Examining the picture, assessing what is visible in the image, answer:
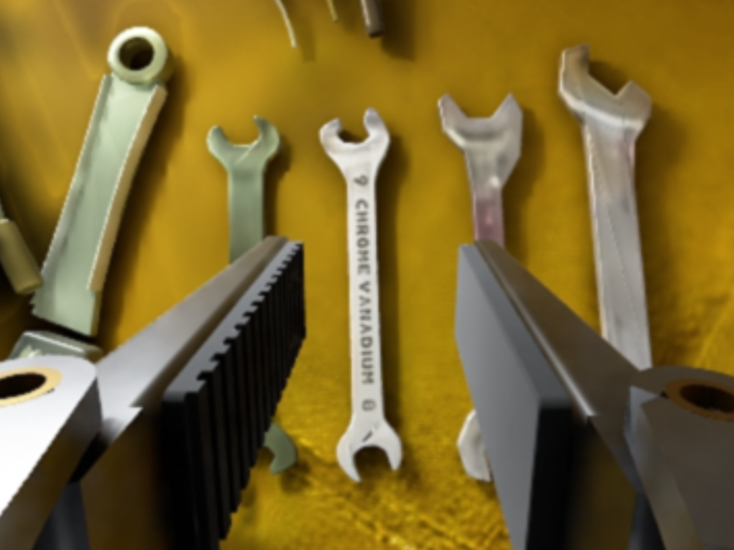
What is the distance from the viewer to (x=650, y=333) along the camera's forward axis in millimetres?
175

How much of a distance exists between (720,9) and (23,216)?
25.1 centimetres

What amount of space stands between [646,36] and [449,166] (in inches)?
3.31

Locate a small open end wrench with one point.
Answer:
[245,158]

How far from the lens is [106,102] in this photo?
0.611 ft

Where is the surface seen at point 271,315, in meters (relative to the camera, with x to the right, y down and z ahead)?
(-0.014, 0.006, 0.082)

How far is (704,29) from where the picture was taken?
18.6cm

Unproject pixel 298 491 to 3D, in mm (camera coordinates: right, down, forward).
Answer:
(-21, 67, 174)

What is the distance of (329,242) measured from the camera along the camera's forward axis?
183 mm

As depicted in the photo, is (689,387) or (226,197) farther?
(226,197)

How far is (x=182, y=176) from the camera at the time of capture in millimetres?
188

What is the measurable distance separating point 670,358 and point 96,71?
0.217 metres

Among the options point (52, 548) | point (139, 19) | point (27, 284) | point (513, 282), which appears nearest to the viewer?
point (52, 548)

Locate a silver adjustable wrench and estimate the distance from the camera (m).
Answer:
[110,133], 0.185 m

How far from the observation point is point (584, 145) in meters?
0.179

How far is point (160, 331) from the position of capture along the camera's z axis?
6.3 centimetres

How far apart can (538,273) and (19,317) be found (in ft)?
0.560

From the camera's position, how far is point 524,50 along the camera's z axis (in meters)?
0.187

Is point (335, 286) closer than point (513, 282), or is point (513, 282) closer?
point (513, 282)
